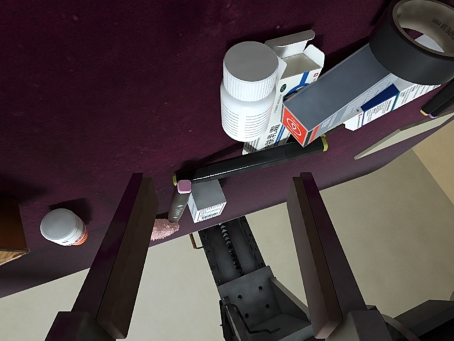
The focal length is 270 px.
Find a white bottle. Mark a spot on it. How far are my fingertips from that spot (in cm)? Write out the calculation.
Where the fingertips would meet: at (222, 190), depth: about 9.9 cm
White bottle: at (70, 231), depth: about 22.4 cm
Forward = object depth - fingertip depth = 22.4 - 9.9 = 12.5 cm
Right of the fingertips: about -13.0 cm
Down from the fingertips: about 4.4 cm
Total distance = sqrt(forward^2 + right^2 + down^2) = sqrt(12.5^2 + (-13.0)^2 + 4.4^2) = 18.6 cm
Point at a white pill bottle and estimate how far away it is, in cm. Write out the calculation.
Position in the image: (247, 126)
Edges: (221, 108), (271, 112)
Size in pixels = sqrt((271 - 221)^2 + (112 - 108)^2) = 50 px
Physical size: about 3.1 cm
Depth = focal length * physical size / size in pixels = 270 * 3.1 / 50 = 16.7 cm
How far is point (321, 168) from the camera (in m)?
0.451
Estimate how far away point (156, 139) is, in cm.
20.1
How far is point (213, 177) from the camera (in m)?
0.250
